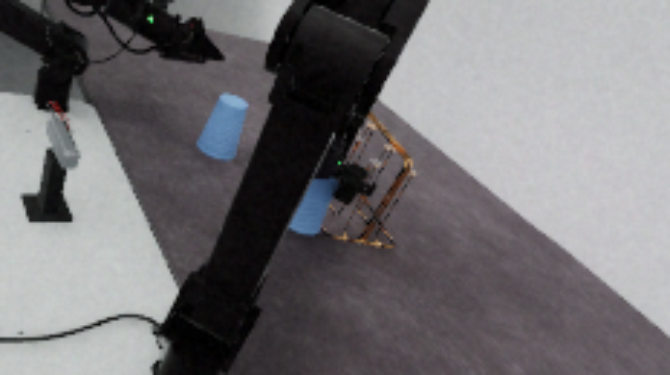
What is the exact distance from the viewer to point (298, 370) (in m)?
0.64

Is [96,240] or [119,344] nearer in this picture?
[119,344]

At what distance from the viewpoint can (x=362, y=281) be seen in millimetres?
872

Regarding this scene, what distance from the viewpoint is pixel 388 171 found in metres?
1.31

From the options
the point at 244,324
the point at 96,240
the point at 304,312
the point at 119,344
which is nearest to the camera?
the point at 244,324

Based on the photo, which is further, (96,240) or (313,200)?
(313,200)

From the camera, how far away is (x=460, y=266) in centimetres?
106.2

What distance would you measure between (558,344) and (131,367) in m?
0.72

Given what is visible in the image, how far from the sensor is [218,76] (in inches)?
53.99

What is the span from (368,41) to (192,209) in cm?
51.5

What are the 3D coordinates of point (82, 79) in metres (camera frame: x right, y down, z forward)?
(-0.520, -0.225, 1.044)

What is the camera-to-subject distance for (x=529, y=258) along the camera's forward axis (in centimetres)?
123.3

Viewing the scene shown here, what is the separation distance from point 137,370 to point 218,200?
0.39m

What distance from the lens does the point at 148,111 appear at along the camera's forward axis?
41.06 inches

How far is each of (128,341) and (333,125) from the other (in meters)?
0.35

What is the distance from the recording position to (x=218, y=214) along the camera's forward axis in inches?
33.24

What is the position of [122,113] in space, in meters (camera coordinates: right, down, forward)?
(-0.409, -0.142, 0.986)

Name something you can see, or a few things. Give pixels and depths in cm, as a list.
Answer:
- blue cup (232, 119): 97.5 cm
